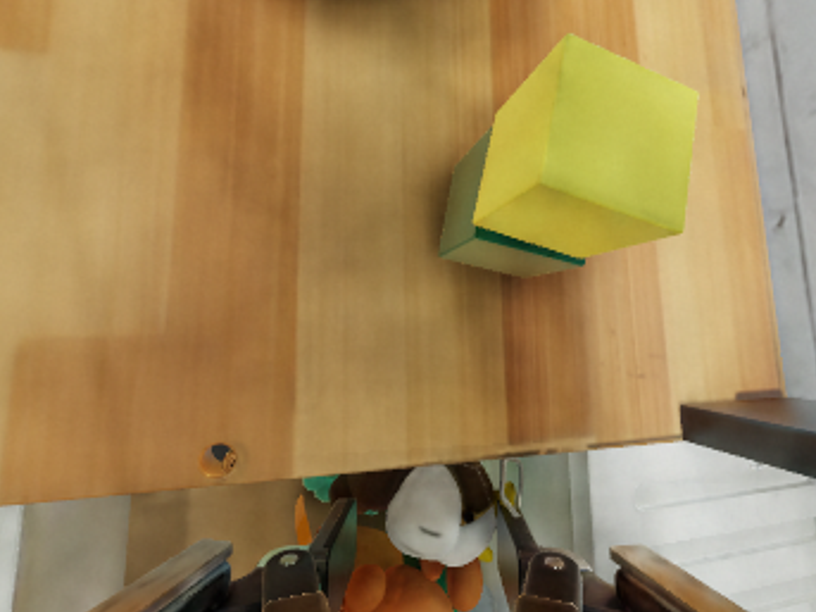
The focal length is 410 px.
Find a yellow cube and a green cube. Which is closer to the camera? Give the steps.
Yellow cube: pixel (591, 177), depth ≈ 6.8 cm
Green cube: pixel (491, 246), depth ≈ 9.8 cm
Comparison: 6.8 < 9.8
Closer to the camera: yellow cube
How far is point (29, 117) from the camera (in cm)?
10.0
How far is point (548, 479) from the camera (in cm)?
14.9
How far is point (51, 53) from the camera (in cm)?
10.3
